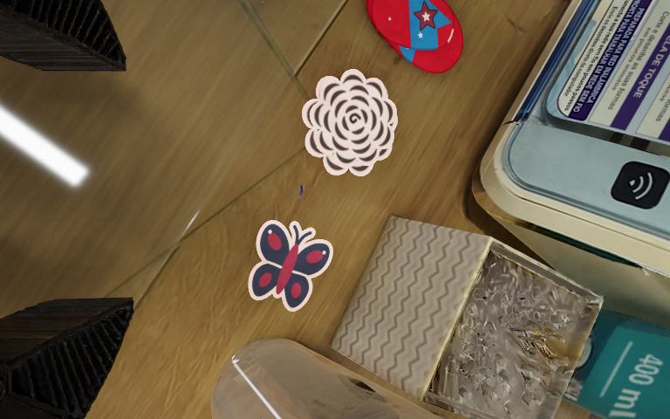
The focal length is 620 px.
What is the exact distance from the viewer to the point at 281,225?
327mm

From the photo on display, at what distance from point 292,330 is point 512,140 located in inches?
6.30

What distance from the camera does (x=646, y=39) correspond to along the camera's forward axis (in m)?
0.323

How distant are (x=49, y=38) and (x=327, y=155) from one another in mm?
200

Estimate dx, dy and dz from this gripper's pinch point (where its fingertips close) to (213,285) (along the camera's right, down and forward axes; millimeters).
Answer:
(11, 46, 125)

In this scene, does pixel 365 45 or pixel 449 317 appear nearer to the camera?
pixel 449 317

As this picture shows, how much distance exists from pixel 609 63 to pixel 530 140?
5.6 cm

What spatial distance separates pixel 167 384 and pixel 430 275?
0.142 meters

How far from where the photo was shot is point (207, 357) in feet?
1.049

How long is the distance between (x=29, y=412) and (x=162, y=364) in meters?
0.181

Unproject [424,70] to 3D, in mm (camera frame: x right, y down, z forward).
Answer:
(51, -79, 355)

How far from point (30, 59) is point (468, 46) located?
0.264m

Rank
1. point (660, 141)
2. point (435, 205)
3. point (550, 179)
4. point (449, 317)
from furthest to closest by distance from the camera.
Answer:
point (435, 205) > point (550, 179) > point (660, 141) > point (449, 317)

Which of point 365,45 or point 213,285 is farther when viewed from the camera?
point 365,45

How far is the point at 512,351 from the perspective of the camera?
0.297 metres

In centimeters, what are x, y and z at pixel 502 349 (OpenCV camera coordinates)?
(7.9, 6.6, 29.4)

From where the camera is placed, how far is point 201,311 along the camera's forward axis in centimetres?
31.6

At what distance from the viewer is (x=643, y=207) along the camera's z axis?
11.49 inches

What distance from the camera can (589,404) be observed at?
1.082 feet

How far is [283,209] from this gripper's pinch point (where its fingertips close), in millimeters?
145

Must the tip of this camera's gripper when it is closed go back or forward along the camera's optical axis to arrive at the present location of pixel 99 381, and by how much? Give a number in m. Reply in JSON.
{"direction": "back", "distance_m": 0.028}

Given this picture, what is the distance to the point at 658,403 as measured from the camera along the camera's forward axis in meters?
0.287

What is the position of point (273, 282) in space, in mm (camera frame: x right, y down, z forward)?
(-32, 38, 329)

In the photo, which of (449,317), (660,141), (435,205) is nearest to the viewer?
(449,317)

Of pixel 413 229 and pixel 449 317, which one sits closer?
pixel 449 317

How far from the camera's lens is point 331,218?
0.342 m

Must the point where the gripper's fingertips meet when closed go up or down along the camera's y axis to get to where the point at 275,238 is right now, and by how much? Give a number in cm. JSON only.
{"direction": "down", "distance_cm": 2.3}
